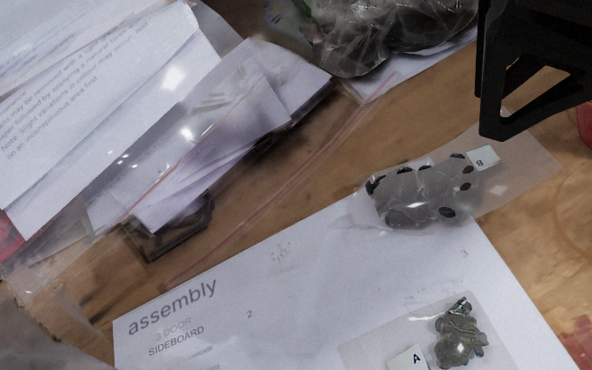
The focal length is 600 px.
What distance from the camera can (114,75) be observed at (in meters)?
0.497

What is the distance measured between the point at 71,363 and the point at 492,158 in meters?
0.339

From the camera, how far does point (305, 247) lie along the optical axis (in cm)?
48.1

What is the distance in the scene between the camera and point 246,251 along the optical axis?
504 millimetres

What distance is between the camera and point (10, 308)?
47.6cm

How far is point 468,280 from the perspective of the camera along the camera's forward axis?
40.4 centimetres

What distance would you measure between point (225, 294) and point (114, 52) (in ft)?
0.721

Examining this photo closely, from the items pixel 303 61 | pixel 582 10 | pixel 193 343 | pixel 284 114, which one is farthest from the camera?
pixel 303 61

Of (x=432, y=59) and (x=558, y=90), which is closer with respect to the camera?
(x=558, y=90)

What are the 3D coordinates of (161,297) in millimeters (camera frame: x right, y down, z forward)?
(-114, 95, 511)

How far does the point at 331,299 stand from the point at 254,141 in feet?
0.582

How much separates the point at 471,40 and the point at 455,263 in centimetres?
23.8

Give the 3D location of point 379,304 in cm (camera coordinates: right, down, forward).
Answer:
(5.9, 8.4, 42.1)

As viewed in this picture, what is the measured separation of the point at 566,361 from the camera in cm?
34.6

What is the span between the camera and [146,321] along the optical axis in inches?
19.74

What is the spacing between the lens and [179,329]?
482mm

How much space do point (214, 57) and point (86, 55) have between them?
0.114 m

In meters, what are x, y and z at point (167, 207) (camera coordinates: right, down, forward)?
(-0.118, 0.021, 0.558)

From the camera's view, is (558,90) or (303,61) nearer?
(558,90)

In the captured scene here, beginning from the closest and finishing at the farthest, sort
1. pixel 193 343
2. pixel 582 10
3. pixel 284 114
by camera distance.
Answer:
pixel 582 10 → pixel 193 343 → pixel 284 114

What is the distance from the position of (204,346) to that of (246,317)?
0.038 meters

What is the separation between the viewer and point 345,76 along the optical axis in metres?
0.574
